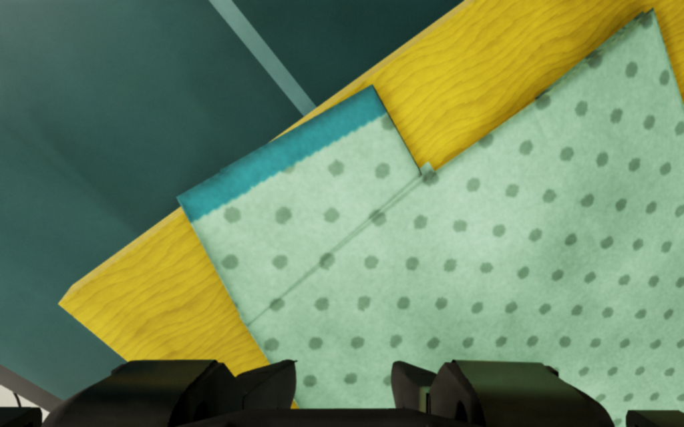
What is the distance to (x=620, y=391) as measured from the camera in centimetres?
32.3

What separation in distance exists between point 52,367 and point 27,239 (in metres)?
0.10

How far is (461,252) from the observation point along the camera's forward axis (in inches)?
9.85

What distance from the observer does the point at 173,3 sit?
0.26 m

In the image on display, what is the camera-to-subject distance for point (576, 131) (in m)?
0.24

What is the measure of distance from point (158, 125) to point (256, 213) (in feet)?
0.39

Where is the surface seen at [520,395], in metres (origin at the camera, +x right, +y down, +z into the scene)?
(0.032, 0.033, 0.076)

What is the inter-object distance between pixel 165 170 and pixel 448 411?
0.26 meters

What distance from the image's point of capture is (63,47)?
0.828 ft

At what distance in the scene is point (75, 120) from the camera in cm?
26.5

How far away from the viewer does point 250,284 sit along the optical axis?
22.1 cm

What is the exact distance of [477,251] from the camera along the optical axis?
253 millimetres

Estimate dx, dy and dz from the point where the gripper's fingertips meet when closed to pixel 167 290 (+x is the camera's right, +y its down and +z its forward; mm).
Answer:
(-91, -28, 51)

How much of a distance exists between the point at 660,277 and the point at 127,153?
14.69 inches

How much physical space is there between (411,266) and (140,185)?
191 mm

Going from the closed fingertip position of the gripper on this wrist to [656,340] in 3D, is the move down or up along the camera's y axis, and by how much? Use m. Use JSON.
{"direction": "down", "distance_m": 0.026}

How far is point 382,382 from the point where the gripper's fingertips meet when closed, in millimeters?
110

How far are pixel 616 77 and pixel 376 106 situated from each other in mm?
138

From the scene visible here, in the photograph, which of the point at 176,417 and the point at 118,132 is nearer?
the point at 176,417

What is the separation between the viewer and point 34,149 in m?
0.26

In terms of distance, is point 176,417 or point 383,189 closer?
point 176,417

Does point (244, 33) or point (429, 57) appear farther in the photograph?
point (244, 33)

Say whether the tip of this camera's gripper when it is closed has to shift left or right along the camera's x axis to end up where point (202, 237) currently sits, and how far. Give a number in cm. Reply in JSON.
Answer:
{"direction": "left", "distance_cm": 7.0}

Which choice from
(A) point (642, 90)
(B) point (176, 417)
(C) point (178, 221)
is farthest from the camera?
(A) point (642, 90)

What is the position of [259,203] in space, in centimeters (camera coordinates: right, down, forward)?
(-4.1, -0.5, 20.9)

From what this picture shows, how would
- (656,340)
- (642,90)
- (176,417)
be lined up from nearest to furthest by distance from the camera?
(176,417) → (642,90) → (656,340)

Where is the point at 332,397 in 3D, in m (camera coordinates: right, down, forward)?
(-0.006, 0.114, 0.257)
